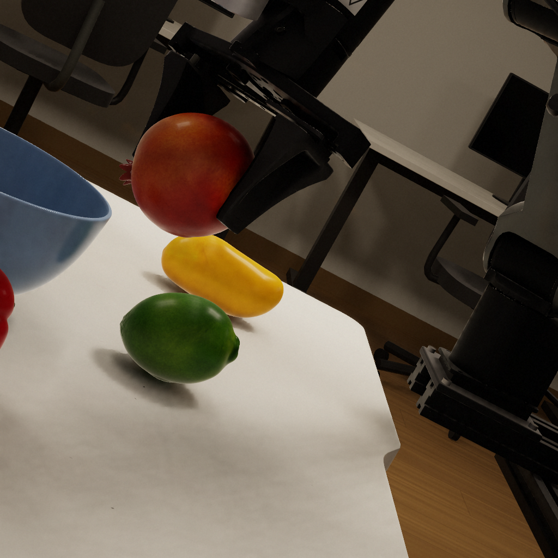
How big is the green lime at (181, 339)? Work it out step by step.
Physical span ≈ 7.7 cm
Edge pixels: (146, 298), (213, 377)
Apparent span = √((213 − 146)² + (377 − 298)²) = 104 px
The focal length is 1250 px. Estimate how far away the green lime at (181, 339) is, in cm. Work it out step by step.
Depth = focal length × physical span ÷ apparent span = 1250 × 7.7 ÷ 104 = 92.5 cm
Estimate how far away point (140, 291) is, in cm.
113.7
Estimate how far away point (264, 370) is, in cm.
110.7
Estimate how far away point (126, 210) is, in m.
1.41
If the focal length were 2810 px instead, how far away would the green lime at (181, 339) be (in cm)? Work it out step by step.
Depth = focal length × physical span ÷ apparent span = 2810 × 7.7 ÷ 104 = 208.0 cm
